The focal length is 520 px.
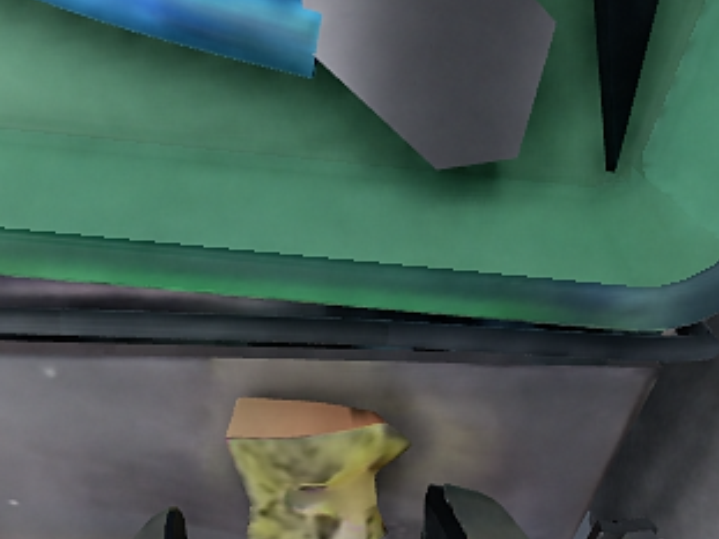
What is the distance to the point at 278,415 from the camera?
10.0 centimetres

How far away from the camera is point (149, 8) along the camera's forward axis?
0.074 m

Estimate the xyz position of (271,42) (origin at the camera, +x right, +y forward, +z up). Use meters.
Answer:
(-0.011, 0.076, 0.026)

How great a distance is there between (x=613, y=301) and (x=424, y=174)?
3.6 cm

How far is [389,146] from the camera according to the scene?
9.3 centimetres

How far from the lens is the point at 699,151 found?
85 mm

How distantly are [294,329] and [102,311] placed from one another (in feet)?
0.125

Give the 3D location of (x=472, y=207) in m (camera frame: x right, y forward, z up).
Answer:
(0.018, 0.089, 0.007)

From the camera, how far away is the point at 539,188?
0.308 ft

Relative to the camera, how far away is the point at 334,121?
9.1cm

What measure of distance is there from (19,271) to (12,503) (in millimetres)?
85

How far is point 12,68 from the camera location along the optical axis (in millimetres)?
87

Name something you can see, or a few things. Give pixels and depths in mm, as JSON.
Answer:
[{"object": "blue handled pliers", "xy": [454, 93], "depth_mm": 79}, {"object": "yellow sponge", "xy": [304, 473], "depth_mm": 98}]

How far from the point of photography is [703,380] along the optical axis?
0.230 meters

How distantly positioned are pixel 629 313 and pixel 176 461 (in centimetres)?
9.9
